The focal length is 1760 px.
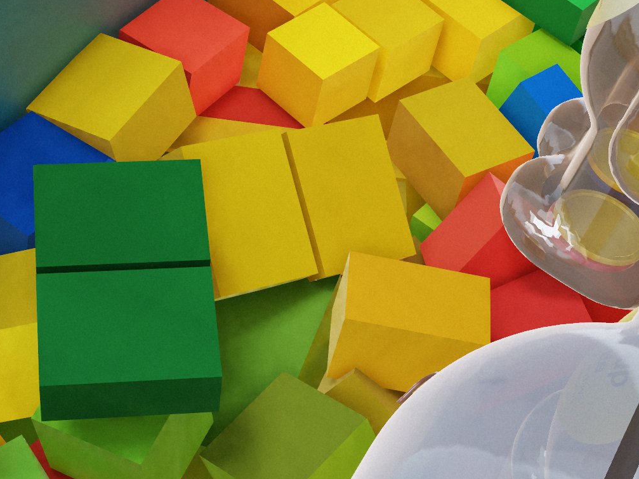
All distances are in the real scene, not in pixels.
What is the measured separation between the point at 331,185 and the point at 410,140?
0.179ft

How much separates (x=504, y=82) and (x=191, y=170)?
0.154m

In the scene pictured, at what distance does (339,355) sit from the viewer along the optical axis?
437 mm

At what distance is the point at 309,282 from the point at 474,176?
63 mm

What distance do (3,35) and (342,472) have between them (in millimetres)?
151

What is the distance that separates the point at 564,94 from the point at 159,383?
0.603ft

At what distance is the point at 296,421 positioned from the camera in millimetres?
421

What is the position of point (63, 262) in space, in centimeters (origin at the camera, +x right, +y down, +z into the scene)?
(-5.9, 0.5, 40.4)

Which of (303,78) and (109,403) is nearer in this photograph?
(109,403)

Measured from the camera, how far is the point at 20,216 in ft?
1.539

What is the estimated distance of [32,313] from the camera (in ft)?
1.415

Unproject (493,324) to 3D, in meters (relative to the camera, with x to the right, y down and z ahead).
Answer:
(0.046, 0.023, 0.470)

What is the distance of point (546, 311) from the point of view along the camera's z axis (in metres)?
0.464

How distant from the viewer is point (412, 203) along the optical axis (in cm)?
53.7

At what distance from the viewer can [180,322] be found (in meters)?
0.397

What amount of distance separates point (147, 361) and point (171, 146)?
14.1 cm

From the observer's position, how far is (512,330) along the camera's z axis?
0.463 meters

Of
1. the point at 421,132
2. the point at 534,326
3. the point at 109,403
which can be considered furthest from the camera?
the point at 421,132

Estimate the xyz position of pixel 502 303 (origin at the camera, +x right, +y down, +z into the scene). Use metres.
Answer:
(0.050, 0.017, 0.476)

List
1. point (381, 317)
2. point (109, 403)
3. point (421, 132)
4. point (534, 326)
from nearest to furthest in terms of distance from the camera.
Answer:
point (109, 403) → point (381, 317) → point (534, 326) → point (421, 132)

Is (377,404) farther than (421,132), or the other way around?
(421,132)

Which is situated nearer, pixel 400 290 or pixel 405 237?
pixel 400 290

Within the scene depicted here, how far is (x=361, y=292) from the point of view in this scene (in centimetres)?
43.6
